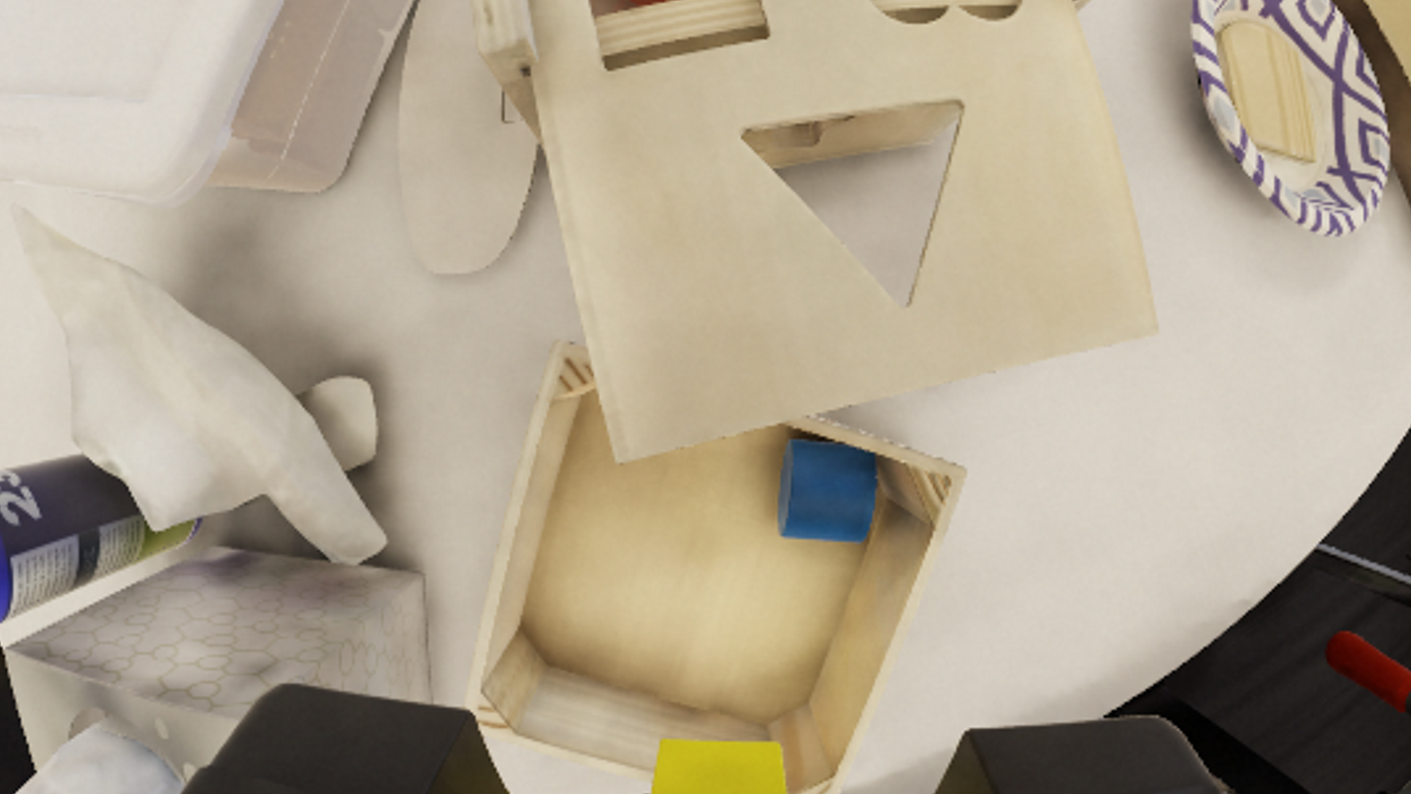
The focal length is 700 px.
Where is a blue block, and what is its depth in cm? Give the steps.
Position in the image: (818, 474)
Endpoints: (780, 487), (874, 496)
Size in the image = √((874 - 780)² + (496 - 487)²) = 94 px
Real size ≈ 3.3 cm
Depth = focal length · real size / size in the image = 700 · 3.3 / 94 = 24.6 cm
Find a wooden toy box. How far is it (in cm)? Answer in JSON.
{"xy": [758, 303], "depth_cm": 13.3}
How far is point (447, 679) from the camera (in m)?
0.271
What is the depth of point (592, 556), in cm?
26.5
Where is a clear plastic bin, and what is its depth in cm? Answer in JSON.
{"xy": [319, 103], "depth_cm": 18.6}
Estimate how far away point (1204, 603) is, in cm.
30.2
